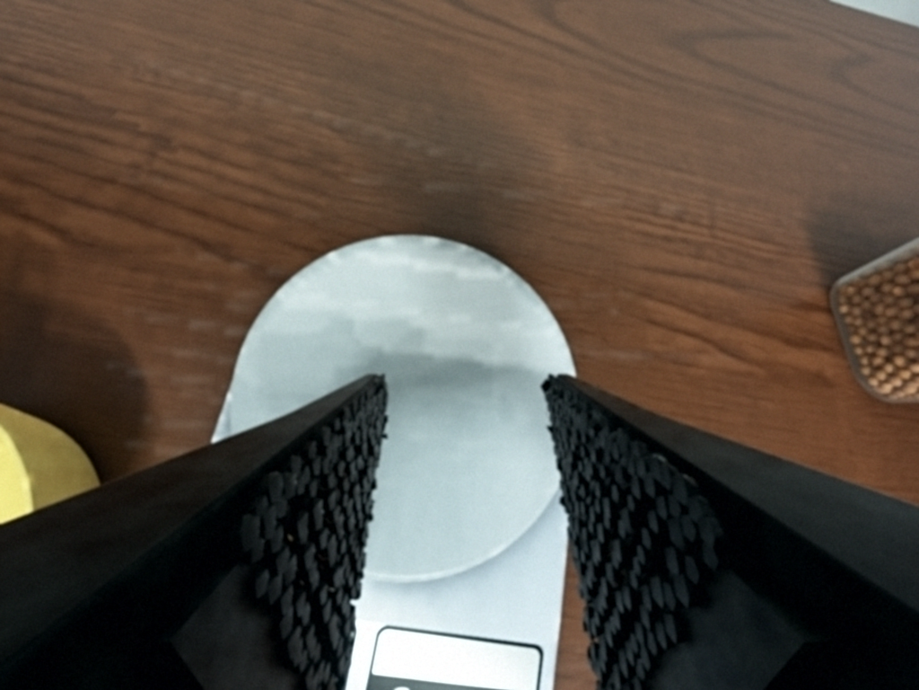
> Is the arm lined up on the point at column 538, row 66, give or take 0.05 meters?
no
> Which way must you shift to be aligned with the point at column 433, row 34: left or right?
left
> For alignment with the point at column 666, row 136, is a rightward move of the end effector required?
yes
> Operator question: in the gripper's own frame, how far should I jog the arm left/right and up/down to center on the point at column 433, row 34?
19 millimeters left / 117 millimeters up
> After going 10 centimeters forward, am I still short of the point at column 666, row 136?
yes
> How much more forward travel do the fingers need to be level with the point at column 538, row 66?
236 millimeters
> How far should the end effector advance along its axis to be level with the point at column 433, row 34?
239 millimeters
